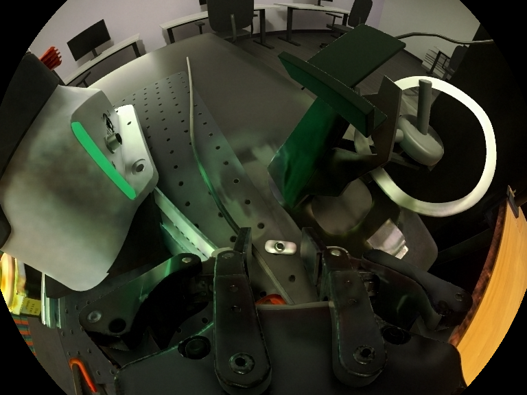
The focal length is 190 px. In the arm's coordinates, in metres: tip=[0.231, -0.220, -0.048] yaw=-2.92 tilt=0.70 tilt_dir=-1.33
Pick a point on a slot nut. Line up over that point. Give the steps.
Slot nut: at (270, 247)
Where the gripper would land: (275, 246)
Error right in the picture ≈ -0.004 m
Error up in the picture ≈ 0.000 m
Picture right, in the arm's axes = (cos(yaw), sin(yaw)) = (cos(-2.92), sin(-2.92)) = (-0.976, -0.220)
Picture up, in the arm's axes = (-sin(yaw), cos(yaw)) = (0.220, -0.976)
Move = error right * picture right + error up * picture up = -0.004 * (-0.976, -0.220) + 0.000 * (0.220, -0.976) = (0.004, 0.001) m
Target = tip + move = (0.231, -0.220) + (0.004, 0.001) = (0.235, -0.219) m
Length of the move = sqrt(0.004^2 + 0.001^2) = 0.004 m
Lined up already (within 0.02 m)? 0.004 < 0.02, so yes
